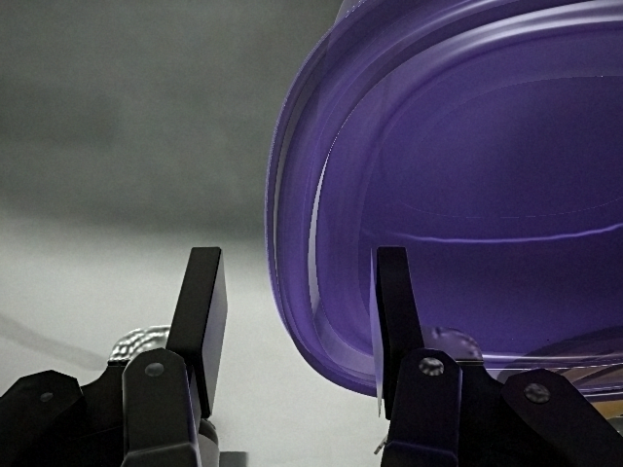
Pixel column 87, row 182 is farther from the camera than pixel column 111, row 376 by 10.3cm.
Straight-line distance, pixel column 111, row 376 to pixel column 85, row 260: 14.7cm.
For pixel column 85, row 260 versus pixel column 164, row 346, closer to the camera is pixel column 164, row 346.
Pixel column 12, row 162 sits 22.3cm from the camera.
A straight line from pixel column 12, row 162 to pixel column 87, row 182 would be 2.5cm long.
